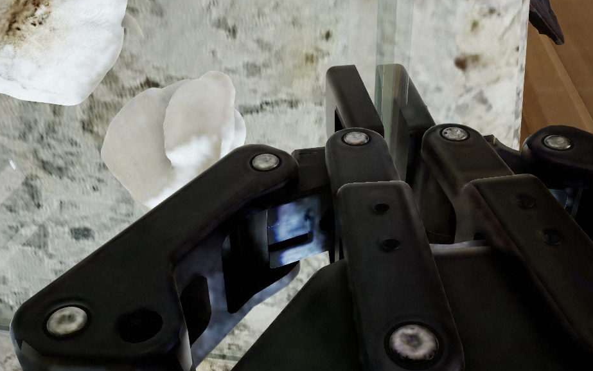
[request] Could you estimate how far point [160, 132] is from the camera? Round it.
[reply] 8 inches.
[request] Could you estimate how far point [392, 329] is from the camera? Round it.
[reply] 3 inches.
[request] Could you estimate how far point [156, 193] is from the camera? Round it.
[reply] 7 inches.
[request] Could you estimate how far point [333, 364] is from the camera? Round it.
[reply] 3 inches.
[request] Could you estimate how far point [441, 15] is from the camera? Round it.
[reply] 10 inches.
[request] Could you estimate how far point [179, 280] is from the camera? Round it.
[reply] 4 inches.
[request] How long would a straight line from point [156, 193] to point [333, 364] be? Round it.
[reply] 4 inches.
